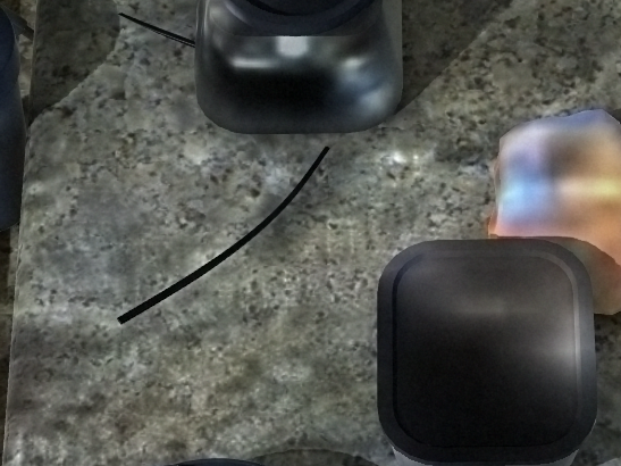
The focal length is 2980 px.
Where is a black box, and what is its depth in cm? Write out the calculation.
Location: (505, 357)
Endpoints: (376, 362), (596, 362)
Size in pixels = 596 - 376 = 220 px
Real size ≈ 14.5 cm
Distance = focal length × real size / size in pixels = 2980 × 14.5 / 220 = 196.4 cm
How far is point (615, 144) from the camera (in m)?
2.09
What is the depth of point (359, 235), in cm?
210.7
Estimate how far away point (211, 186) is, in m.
2.13
